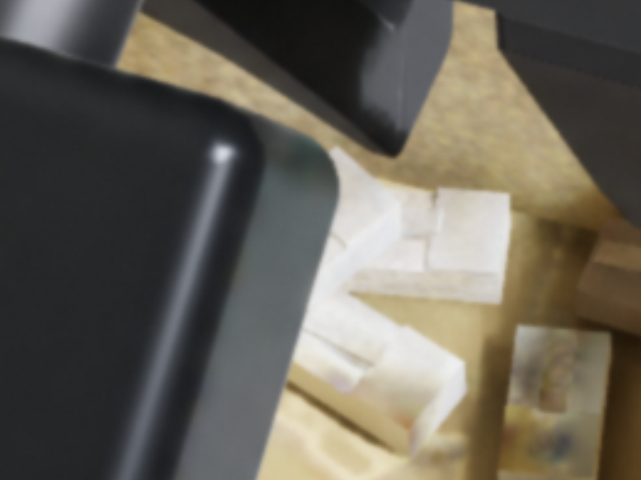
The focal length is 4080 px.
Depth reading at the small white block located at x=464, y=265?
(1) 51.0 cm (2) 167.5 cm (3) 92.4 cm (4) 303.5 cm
(1)
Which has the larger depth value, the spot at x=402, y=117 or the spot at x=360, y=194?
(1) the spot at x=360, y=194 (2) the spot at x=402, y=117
(1)
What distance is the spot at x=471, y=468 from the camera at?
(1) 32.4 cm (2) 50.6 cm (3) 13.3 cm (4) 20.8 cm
(2)
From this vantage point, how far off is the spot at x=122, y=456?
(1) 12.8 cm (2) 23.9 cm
(2)
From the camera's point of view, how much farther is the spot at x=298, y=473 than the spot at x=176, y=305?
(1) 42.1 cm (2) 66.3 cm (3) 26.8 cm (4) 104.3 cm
(3)
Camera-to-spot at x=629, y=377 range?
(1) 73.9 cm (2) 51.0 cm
(2)
